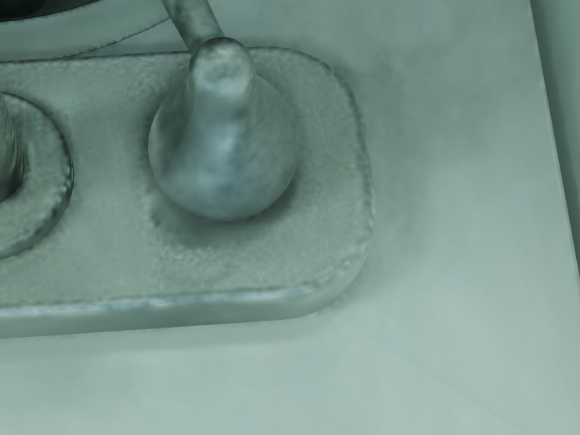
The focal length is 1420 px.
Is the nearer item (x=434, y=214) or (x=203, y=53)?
(x=203, y=53)

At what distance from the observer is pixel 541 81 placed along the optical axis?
1.049 feet

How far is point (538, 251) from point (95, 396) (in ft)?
0.320

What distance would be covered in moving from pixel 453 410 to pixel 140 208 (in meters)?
0.075

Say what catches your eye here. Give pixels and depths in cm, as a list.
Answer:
- toy tap knob (230, 145): 26.5 cm

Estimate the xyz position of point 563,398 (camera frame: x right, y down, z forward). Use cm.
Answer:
(5.5, 3.7, 28.8)

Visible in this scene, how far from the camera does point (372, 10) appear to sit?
32.7 cm

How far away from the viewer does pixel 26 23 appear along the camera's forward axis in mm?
322

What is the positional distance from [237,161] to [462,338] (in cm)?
6.3

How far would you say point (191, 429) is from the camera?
28.4 cm

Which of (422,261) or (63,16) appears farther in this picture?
(63,16)

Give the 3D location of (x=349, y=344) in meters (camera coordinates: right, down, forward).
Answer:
(0.012, 0.026, 0.292)

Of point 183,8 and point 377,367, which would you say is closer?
point 183,8

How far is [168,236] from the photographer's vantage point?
0.285 metres

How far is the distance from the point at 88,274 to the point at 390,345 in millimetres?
64

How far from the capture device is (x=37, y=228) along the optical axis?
27.9 cm

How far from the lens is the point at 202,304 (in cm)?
28.1

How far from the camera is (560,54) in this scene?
1.047 ft
